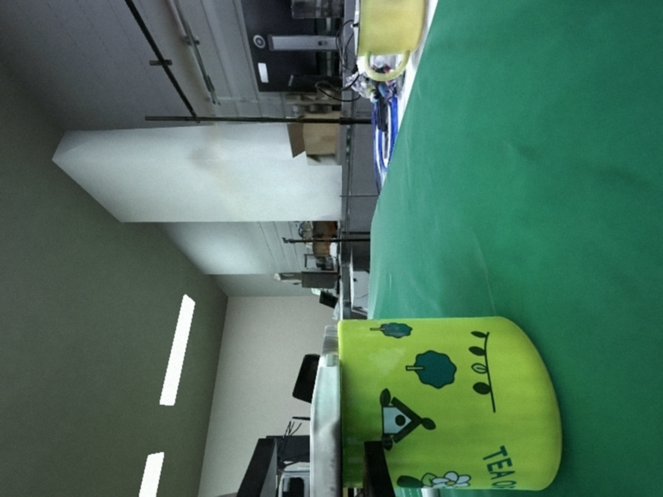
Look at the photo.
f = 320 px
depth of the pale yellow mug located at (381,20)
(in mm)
405 millimeters.
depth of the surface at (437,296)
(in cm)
29.6 centimeters.
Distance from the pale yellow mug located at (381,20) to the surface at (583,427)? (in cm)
45.9 centimeters.
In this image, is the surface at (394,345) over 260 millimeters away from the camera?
No.
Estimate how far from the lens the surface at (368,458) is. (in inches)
4.3 inches.
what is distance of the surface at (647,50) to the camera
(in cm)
9.8 centimeters.
